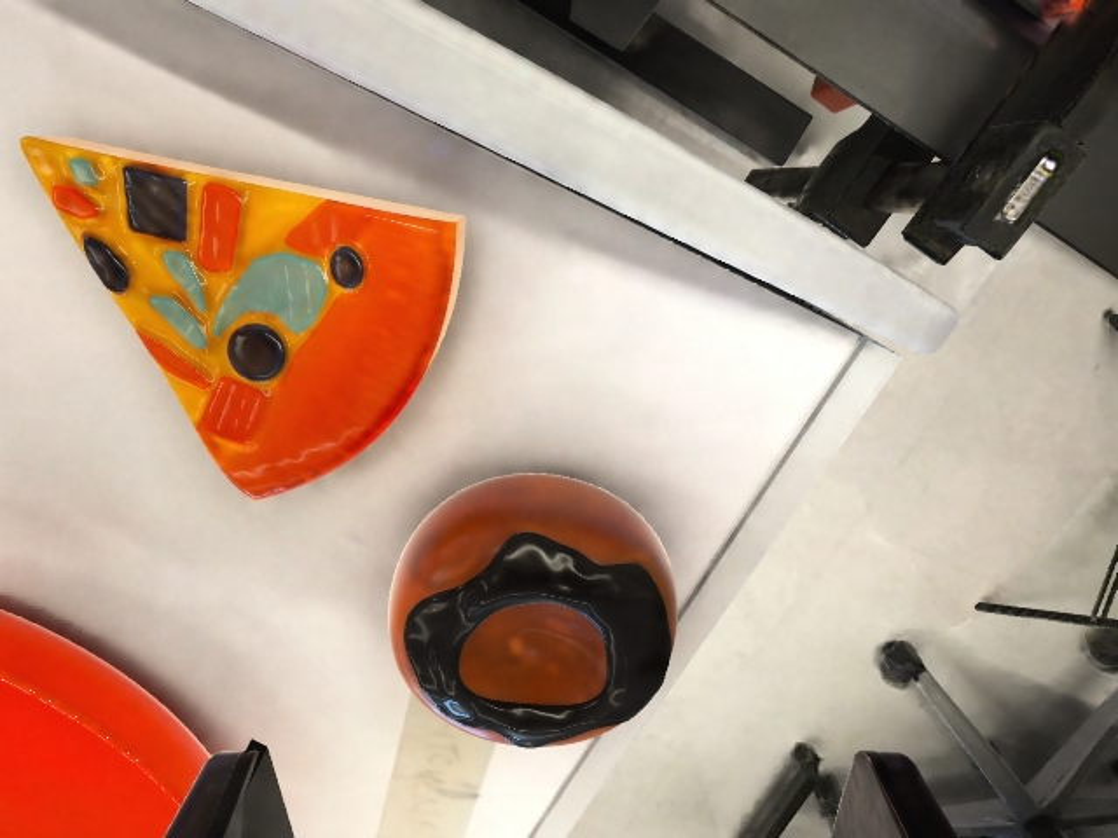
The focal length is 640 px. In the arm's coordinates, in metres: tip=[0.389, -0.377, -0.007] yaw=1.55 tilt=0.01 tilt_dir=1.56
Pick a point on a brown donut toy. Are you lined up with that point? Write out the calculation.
Brown donut toy: pixel (570, 563)
Going straight down, the gripper lands at: (557, 614)
Gap right in the picture ~ 0.002 m
Gap up in the picture ~ 0.012 m
Picture right, in the arm's axes = (cos(yaw), sin(yaw)) = (cos(1.55), sin(1.55)) = (0.021, 1.000)
Picture up, in the arm's axes = (-sin(yaw), cos(yaw)) = (-1.000, 0.021)
Move = gap right * picture right + gap up * picture up = 0.002 * (0.021, 1.000) + 0.012 * (-1.000, 0.021) = (-0.012, 0.002) m
New position = tip + move = (0.389, -0.377) + (-0.012, 0.002) = (0.377, -0.375) m
Distance to move = sqrt((-0.012)**2 + 0.002**2) = 0.012 m
Lined up (within 0.02 m)? 0.012 < 0.02, so yes
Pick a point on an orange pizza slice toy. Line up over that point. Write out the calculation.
Orange pizza slice toy: pixel (313, 304)
Going straight down, the gripper lands at: (557, 614)
Gap right in the picture ~ -0.040 m
Gap up in the picture ~ 0.058 m
Picture right, in the arm's axes = (cos(yaw), sin(yaw)) = (cos(1.55), sin(1.55)) = (0.021, 1.000)
Picture up, in the arm's axes = (-sin(yaw), cos(yaw)) = (-1.000, 0.021)
Move = gap right * picture right + gap up * picture up = -0.040 * (0.021, 1.000) + 0.058 * (-1.000, 0.021) = (-0.059, -0.039) m
New position = tip + move = (0.389, -0.377) + (-0.059, -0.039) = (0.330, -0.416) m
Distance to move = sqrt((-0.059)**2 + (-0.039)**2) = 0.071 m
Lined up already (within 0.02 m)? 0.071 >= 0.02, so no
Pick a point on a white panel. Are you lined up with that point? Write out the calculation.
White panel: pixel (605, 156)
Going straight down, the gripper lands at: (557, 614)
Gap right in the picture ~ 0.005 m
Gap up in the picture ~ 0.081 m
Picture right, in the arm's axes = (cos(yaw), sin(yaw)) = (cos(1.55), sin(1.55)) = (0.021, 1.000)
Picture up, in the arm's axes = (-sin(yaw), cos(yaw)) = (-1.000, 0.021)
Move = gap right * picture right + gap up * picture up = 0.005 * (0.021, 1.000) + 0.081 * (-1.000, 0.021) = (-0.081, 0.007) m
New position = tip + move = (0.389, -0.377) + (-0.081, 0.007) = (0.308, -0.370) m
Distance to move = sqrt((-0.081)**2 + 0.007**2) = 0.081 m
Lined up (within 0.02 m)? 0.081 >= 0.02, so no
